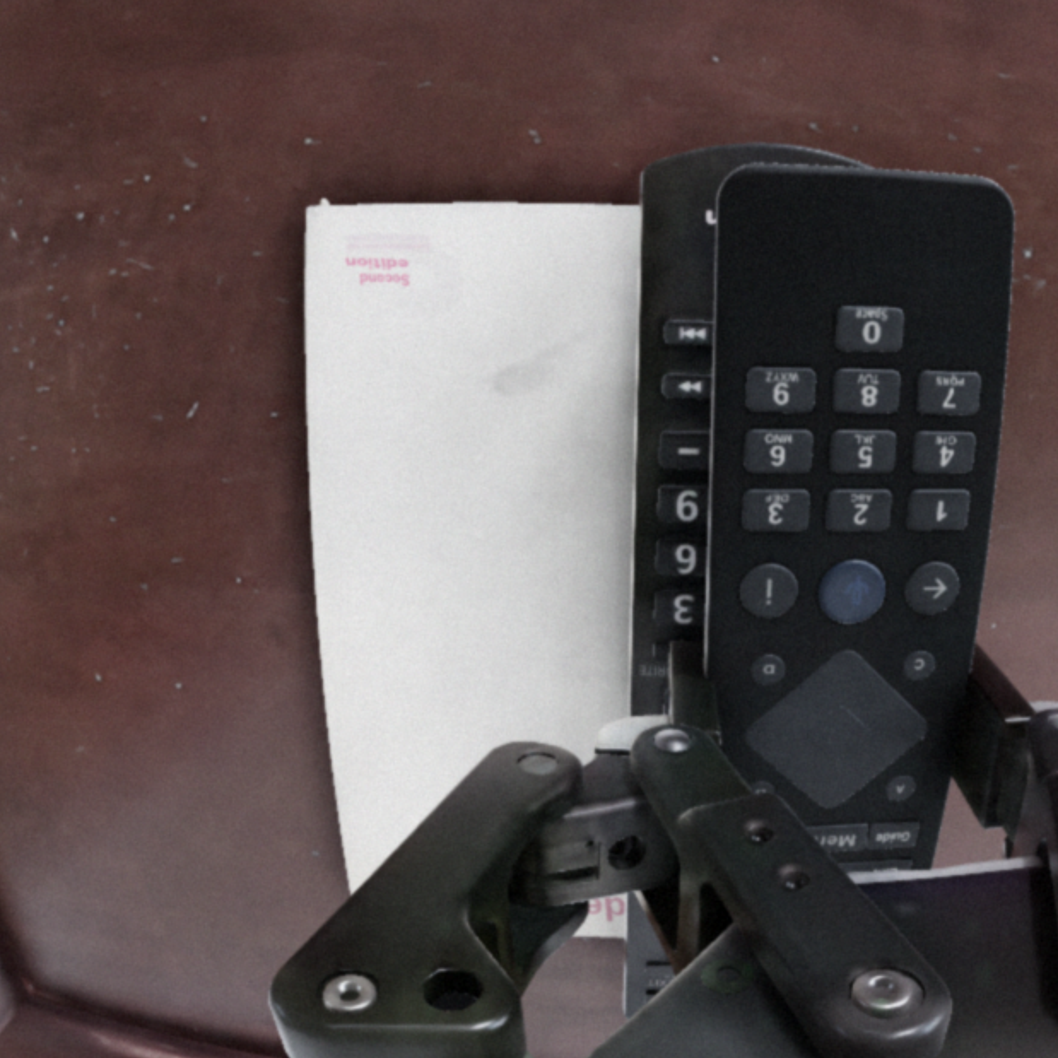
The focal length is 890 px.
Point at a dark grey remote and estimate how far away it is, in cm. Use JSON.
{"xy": [901, 378], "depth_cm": 13.1}
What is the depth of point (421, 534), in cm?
19.4
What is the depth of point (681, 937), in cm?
10.2
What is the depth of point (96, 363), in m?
0.193
